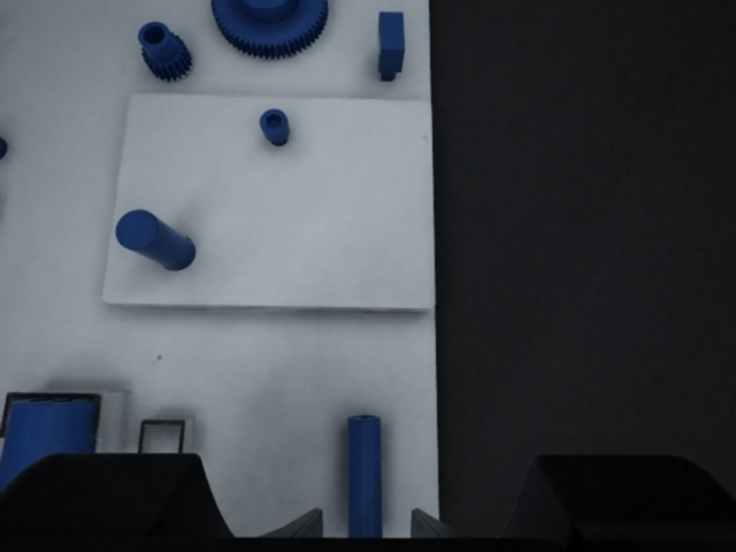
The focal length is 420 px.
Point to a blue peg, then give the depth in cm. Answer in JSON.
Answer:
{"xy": [129, 231], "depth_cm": 15.5}

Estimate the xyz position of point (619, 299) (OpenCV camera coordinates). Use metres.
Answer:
(0.128, 0.012, 0.212)

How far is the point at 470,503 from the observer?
0.191 metres

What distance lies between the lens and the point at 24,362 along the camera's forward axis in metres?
0.193

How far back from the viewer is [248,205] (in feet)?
0.644

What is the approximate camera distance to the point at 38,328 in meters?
0.196

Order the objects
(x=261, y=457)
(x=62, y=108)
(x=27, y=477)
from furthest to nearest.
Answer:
1. (x=62, y=108)
2. (x=261, y=457)
3. (x=27, y=477)

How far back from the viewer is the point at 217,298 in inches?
7.37

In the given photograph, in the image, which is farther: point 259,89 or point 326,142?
point 259,89

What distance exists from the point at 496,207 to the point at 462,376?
90mm

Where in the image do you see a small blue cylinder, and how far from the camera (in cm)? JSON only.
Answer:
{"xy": [271, 124], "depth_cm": 19.4}

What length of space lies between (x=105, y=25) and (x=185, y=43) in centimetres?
4.6

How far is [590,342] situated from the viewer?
0.208m

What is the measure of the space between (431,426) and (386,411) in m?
0.022

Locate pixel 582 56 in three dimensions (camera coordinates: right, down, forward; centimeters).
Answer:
(12.4, -12.7, 24.0)

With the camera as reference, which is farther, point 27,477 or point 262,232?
point 262,232

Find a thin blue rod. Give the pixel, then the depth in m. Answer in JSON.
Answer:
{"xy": [359, 504], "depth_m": 0.171}

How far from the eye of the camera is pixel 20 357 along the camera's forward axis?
0.634 feet

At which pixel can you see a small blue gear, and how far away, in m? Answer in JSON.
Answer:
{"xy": [162, 56], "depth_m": 0.210}

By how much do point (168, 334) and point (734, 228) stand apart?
29.5cm

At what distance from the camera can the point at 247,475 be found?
0.186 meters
